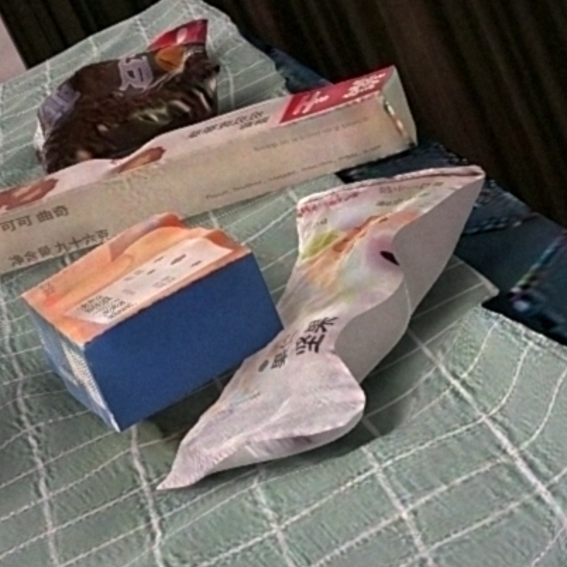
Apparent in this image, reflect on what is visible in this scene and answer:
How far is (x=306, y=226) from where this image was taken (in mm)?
1001

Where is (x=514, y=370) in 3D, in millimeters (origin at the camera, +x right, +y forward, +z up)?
(94, 792, -35)

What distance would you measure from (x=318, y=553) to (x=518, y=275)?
9.14 inches

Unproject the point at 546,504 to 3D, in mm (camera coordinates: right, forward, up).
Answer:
(96, 707, -80)

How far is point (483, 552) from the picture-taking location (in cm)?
70.4

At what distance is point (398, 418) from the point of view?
847mm

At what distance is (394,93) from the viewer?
1.16 meters

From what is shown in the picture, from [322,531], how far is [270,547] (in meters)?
0.02

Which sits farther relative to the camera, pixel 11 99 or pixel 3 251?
pixel 11 99

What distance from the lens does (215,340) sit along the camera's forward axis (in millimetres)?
903

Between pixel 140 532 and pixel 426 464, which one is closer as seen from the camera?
pixel 426 464

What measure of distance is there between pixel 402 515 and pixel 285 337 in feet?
0.55

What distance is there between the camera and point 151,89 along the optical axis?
1383mm

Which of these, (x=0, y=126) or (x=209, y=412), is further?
(x=0, y=126)

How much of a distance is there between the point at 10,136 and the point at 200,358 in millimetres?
741

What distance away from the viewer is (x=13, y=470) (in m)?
0.98

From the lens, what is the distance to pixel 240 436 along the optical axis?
858 mm

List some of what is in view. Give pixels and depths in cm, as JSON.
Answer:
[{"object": "white snack bag", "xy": [343, 267], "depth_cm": 92.4}]
